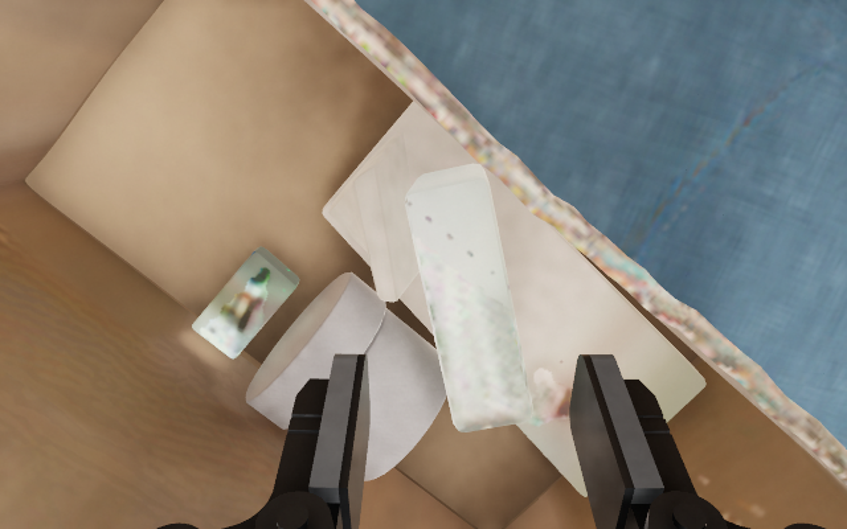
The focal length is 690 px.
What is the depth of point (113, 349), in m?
0.21
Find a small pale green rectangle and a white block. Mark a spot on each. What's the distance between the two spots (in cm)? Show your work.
Small pale green rectangle: at (264, 296), depth ≈ 24.1 cm
White block: at (461, 238), depth ≈ 17.4 cm
Offset across the image ≈ 6.8 cm
Depth offset = 24.1 − 17.4 = 6.7 cm
Distance = √(offset across the image² + depth offset²) = √(6.8² + 6.7²) = 9.5 cm
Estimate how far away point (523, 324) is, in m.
0.23
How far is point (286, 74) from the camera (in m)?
0.23
